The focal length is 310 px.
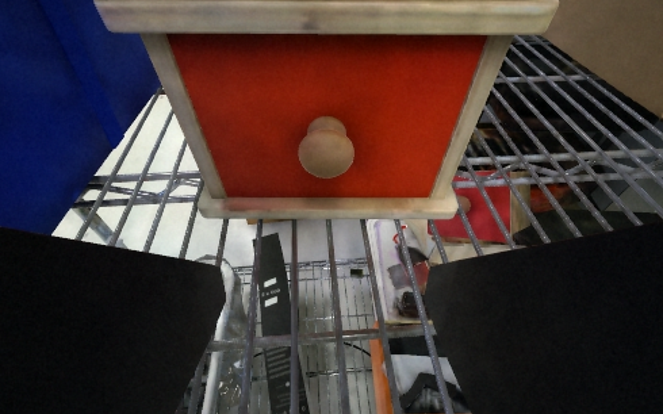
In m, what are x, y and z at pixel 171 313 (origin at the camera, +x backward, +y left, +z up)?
(-0.057, 0.030, -0.020)

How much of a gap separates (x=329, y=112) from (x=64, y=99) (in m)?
0.151

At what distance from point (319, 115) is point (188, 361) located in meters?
0.105

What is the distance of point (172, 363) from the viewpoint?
0.190 ft

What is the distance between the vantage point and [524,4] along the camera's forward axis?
0.096 m

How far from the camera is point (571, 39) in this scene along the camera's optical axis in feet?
1.034

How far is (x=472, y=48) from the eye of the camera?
114 mm

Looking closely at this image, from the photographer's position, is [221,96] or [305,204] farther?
[305,204]

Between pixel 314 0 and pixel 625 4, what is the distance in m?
0.346

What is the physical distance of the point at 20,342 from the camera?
0.031 meters

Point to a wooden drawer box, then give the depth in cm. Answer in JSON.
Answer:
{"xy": [275, 100], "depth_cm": 13.0}

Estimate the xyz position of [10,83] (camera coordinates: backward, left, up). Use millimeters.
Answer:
(-138, 145, 56)

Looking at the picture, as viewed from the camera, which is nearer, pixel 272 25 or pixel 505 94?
pixel 272 25

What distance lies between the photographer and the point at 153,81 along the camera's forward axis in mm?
261

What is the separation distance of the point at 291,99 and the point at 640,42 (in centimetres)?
32.6

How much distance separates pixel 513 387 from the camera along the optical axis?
4.7 centimetres

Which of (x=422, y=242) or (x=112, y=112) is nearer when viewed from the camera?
(x=112, y=112)

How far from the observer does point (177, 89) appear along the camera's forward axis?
0.125m
